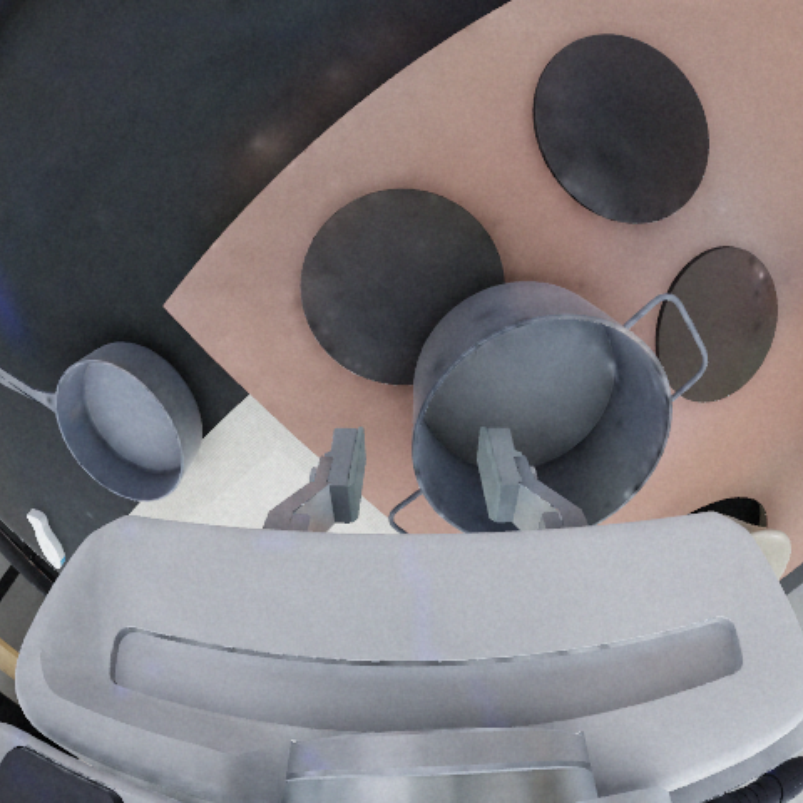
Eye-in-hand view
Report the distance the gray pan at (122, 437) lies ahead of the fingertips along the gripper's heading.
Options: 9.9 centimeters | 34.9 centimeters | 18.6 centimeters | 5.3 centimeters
9.9 centimeters

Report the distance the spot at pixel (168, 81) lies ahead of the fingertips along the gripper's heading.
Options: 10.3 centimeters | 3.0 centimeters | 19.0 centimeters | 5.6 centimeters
10.3 centimeters

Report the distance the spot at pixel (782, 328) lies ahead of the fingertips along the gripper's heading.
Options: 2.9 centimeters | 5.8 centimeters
5.8 centimeters

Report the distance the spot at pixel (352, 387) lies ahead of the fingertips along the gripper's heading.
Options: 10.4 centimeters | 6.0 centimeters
6.0 centimeters

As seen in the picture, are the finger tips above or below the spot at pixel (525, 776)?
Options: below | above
above

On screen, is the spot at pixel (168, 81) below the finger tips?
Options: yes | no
no

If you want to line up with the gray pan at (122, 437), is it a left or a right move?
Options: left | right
left

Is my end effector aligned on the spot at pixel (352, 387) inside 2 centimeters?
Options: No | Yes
No

